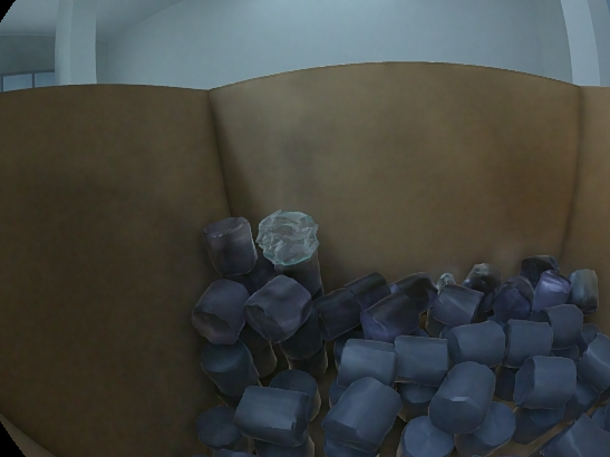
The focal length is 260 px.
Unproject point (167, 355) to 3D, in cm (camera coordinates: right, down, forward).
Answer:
(-13.3, 12.1, 20.8)

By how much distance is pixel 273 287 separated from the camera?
26.1 cm

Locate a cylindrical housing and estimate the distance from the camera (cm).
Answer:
(475, 381), 16.7 cm

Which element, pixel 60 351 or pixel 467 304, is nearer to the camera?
pixel 60 351

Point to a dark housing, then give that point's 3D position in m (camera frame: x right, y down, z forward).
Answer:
(336, 309), at (0.036, 0.096, 0.299)

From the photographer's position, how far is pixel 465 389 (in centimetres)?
16.2

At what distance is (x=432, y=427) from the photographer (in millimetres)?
174

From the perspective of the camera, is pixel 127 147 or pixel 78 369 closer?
pixel 78 369

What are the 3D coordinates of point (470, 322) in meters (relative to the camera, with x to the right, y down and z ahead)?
(0.194, 0.114, 0.253)

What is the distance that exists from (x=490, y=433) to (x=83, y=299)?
35.4cm

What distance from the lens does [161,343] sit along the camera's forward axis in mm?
202

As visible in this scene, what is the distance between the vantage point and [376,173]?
0.311 m

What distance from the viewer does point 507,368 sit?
0.205 metres

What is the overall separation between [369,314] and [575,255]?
0.373 meters

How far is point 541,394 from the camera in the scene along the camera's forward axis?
0.131 metres

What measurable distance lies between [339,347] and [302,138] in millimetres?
262

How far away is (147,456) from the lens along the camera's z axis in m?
0.138

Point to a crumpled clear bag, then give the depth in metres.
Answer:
(279, 245), 0.289 metres

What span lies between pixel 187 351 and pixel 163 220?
0.458 feet

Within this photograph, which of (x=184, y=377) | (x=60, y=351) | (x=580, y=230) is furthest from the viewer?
(x=580, y=230)
